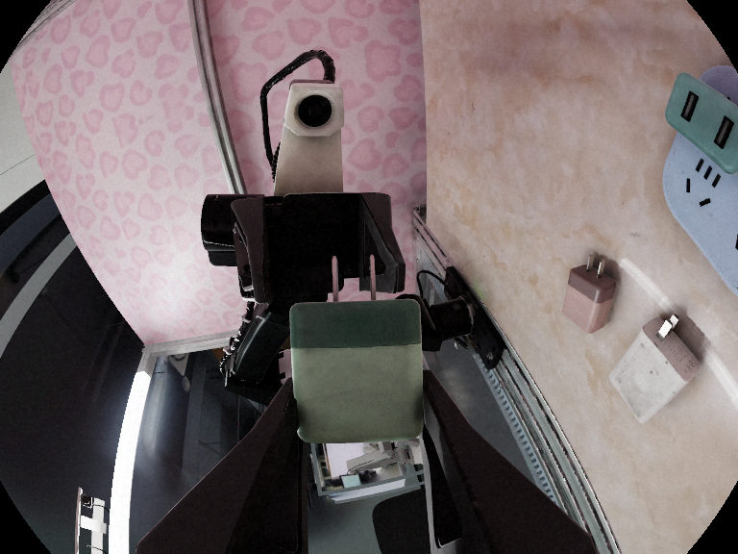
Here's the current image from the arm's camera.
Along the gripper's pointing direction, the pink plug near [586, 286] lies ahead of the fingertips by 8.4 cm.
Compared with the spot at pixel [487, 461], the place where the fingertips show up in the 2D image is higher.
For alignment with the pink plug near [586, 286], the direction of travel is right.
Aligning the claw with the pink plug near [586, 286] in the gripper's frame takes 18.1 cm to the right and 1.8 cm down.
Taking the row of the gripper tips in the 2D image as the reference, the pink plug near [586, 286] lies above it.
